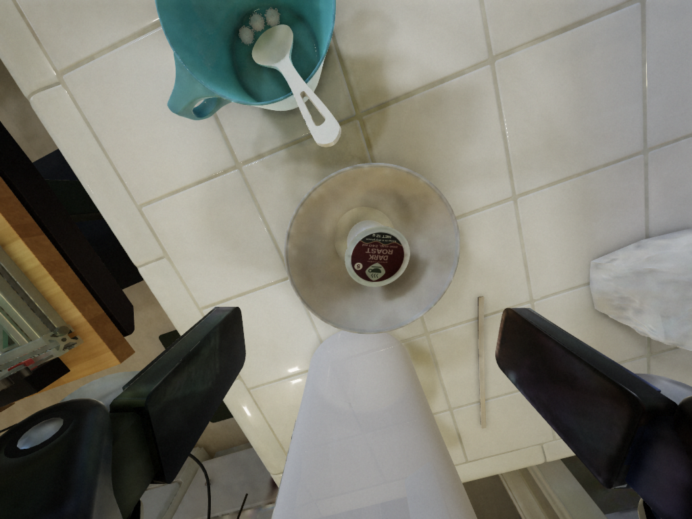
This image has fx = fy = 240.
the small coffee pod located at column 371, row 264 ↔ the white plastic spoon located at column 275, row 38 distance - 18 cm
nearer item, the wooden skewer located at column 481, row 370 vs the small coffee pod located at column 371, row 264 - The small coffee pod
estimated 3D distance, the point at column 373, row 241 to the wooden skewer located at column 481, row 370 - 21 cm
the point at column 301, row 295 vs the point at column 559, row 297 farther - The point at column 559, row 297
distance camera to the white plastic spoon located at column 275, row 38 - 18 cm
